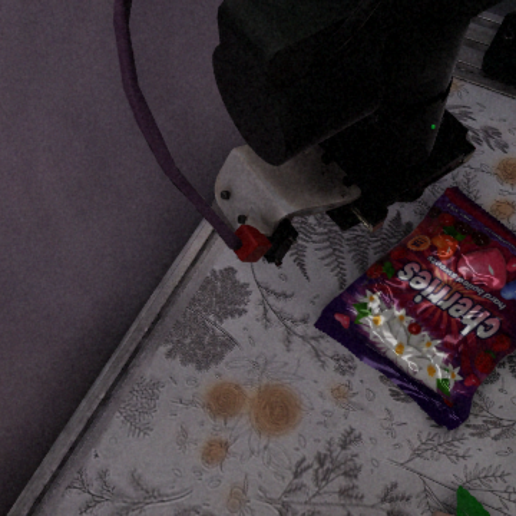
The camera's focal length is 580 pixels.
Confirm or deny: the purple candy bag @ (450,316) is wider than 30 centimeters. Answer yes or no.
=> no
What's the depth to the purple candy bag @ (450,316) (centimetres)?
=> around 43.5 centimeters
